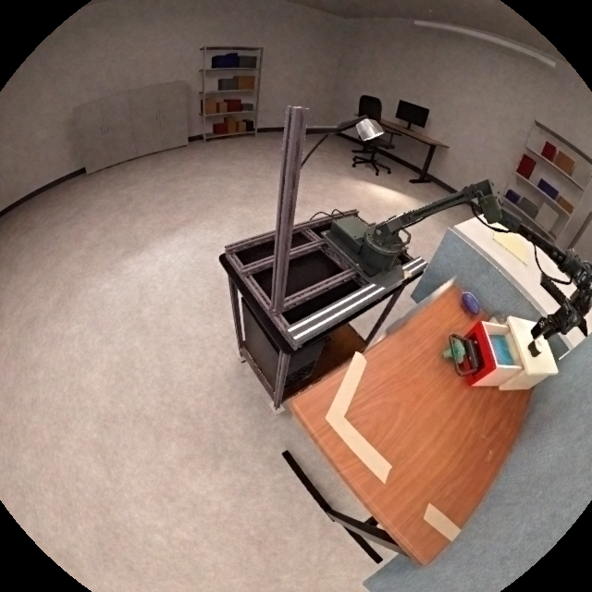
Input: Need depth of the point at (289,561) from the camera. Report lengths in m. Leave out the unit.
Output: 0.556
Input: Need depth of the point at (457,370) from the camera. Report lengths in m. Leave out the unit.
Output: 0.401
Input: Need depth of the red-fronted drawer near (476,370) from the camera. Report lengths in m. Leave out the unit.
Output: 0.398
Input: Need depth of the point at (187,412) from the camera. Report lengths in m. Leave out the unit.
Output: 0.934
Input: Need depth of the point at (363,226) from the camera. Report lengths in m. Leave out the unit.
Output: 0.658
Input: Need depth of the point at (376,273) from the camera. Report lengths in m. Leave out the unit.
Output: 0.585
Input: How far off is the point at (246,253) from whoever took this picture, in m? Leave out the unit.
Output: 0.676
Input: Compute the norm of the vector from the point at (376,273) to the red-fronted drawer near (476,370). Report lengths in m. Leave out the unit.
Output: 0.330
